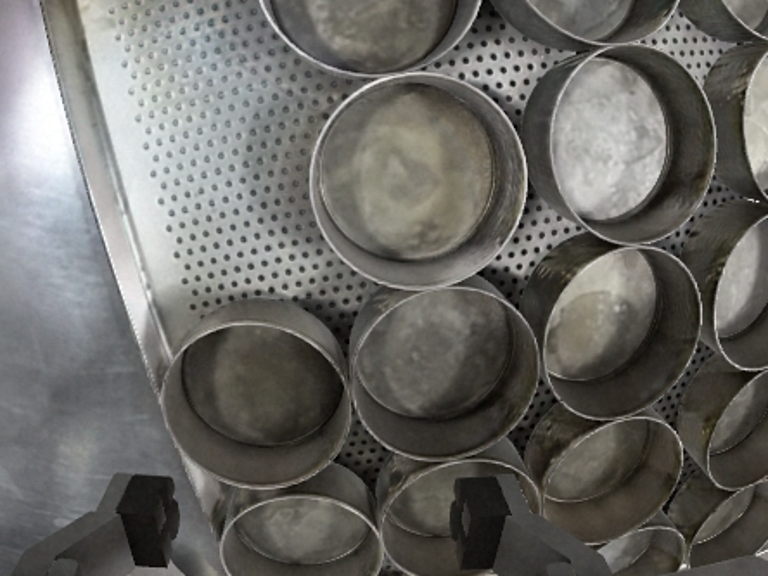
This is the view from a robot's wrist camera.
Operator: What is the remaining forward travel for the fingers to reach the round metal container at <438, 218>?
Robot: 3.1 in.
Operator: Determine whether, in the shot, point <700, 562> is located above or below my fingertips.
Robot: Below.
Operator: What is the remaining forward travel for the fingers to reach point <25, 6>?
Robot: 3.2 in.
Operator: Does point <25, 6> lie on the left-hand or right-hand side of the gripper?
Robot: Left.
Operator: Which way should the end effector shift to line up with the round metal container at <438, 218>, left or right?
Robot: Right.
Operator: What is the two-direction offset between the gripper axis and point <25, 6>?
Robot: Left 4.1 in / up 5.3 in.
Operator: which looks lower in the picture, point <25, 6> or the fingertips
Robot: The fingertips.
